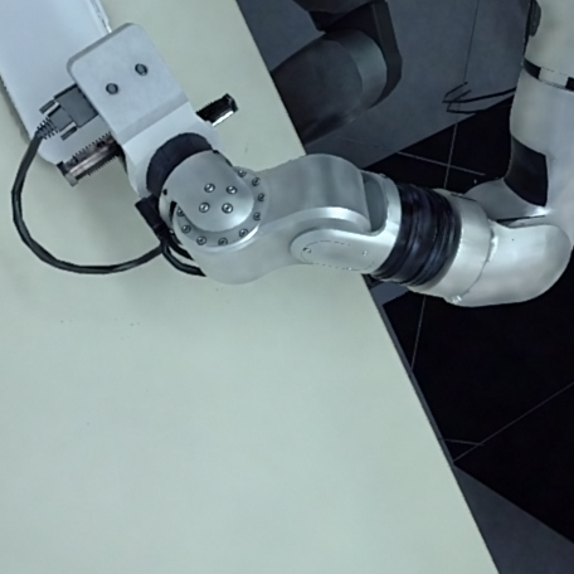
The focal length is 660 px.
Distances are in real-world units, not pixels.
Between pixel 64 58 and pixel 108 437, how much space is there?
30.4cm

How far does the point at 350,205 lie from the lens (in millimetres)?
353

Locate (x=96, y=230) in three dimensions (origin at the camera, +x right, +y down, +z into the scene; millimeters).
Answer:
(-157, -47, 545)

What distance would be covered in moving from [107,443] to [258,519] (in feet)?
0.489

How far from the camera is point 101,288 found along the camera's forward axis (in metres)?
0.549

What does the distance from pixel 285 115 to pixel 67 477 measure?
0.355 m

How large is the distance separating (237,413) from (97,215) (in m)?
0.207

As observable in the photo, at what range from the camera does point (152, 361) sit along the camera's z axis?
0.564 metres

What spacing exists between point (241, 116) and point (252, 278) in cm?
23.2

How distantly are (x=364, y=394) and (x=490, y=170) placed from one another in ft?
3.389

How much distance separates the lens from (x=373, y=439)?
62.2cm

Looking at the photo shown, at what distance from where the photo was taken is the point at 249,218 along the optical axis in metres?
0.362

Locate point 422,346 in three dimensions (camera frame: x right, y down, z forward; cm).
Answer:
(30.2, 13.1, 148.0)

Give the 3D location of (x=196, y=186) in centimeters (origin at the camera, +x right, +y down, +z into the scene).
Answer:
(-5.1, -5.7, 37.0)

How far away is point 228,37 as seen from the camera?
561mm

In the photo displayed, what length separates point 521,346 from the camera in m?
1.547

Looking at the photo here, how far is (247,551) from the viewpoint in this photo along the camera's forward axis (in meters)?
0.598

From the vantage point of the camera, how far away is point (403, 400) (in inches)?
24.71
